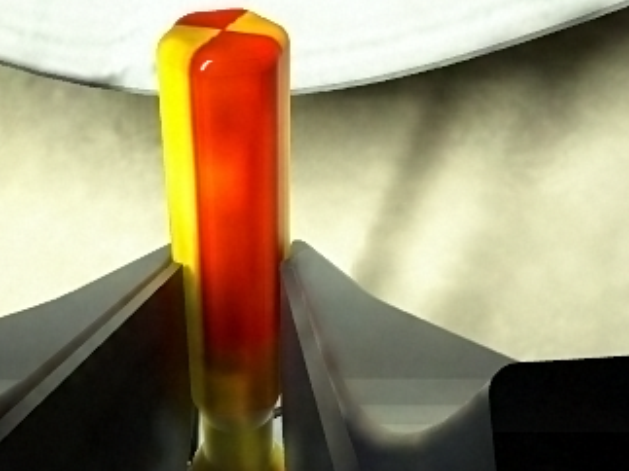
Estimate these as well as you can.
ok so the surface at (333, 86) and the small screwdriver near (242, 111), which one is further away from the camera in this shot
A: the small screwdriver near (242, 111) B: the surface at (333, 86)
B
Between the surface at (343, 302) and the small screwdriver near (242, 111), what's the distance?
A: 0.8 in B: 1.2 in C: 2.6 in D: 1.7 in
A
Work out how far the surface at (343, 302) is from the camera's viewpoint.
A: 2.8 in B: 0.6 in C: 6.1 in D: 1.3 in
A
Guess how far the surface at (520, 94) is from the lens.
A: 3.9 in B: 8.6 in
B
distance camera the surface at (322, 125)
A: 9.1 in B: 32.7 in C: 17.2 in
A
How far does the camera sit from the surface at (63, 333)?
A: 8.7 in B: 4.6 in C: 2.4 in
C
